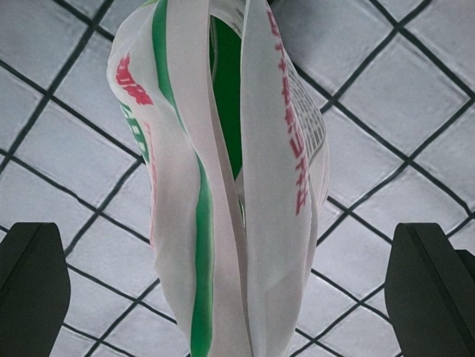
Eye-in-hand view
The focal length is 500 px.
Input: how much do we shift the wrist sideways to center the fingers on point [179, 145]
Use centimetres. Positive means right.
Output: -1.0
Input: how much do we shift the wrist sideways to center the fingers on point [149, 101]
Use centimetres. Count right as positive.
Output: -1.7
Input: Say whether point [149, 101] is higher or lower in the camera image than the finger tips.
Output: higher
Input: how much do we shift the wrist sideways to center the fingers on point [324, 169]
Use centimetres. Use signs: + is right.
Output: 2.7
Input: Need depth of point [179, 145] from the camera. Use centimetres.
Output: 10.8
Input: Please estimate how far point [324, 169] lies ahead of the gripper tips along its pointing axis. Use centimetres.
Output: 4.2
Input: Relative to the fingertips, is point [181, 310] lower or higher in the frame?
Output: lower
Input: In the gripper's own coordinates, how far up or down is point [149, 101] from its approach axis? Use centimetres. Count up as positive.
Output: 2.6
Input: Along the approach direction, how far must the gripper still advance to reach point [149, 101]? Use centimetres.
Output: 2.2
